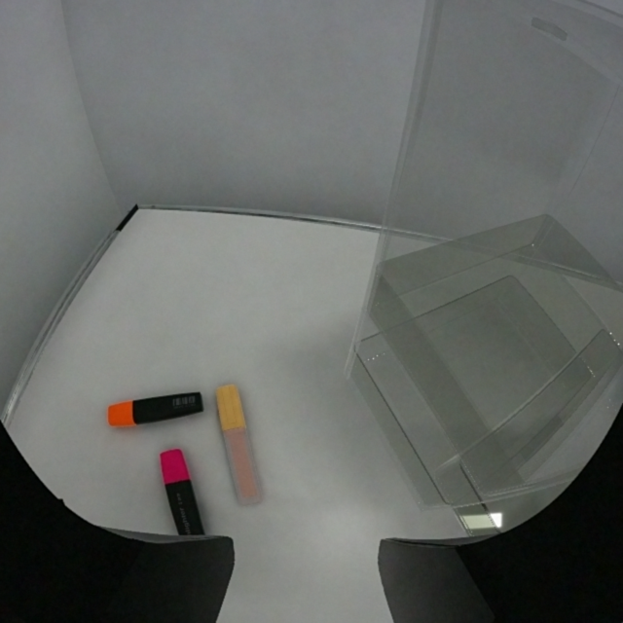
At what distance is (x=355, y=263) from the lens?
423mm

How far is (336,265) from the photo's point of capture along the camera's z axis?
419 millimetres

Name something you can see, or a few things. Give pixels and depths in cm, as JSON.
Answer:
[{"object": "yellow-capped highlighter", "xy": [240, 470], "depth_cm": 24.9}, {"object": "pink-capped black highlighter", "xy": [180, 497], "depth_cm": 22.7}, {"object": "orange-capped black highlighter", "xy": [143, 416], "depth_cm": 26.9}]

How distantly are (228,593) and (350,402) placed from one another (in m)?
0.218

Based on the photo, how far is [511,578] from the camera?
2.9 centimetres

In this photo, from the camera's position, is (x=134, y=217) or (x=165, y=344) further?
(x=134, y=217)

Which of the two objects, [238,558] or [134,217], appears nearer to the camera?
[238,558]

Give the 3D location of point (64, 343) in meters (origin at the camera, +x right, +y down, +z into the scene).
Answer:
(-0.318, 0.041, 0.327)

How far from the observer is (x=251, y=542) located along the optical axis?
0.222 m

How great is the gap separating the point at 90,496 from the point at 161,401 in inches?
5.17

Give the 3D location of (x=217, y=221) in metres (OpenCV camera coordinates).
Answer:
(-0.145, -0.139, 0.469)

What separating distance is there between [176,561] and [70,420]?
335 millimetres

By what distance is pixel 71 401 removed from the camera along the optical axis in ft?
0.930

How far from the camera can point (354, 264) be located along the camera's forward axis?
0.421 m

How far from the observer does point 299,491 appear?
253 mm

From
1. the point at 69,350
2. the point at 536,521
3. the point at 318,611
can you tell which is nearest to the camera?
the point at 536,521

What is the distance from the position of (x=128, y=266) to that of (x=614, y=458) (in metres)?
0.495

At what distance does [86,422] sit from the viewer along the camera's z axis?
0.891ft
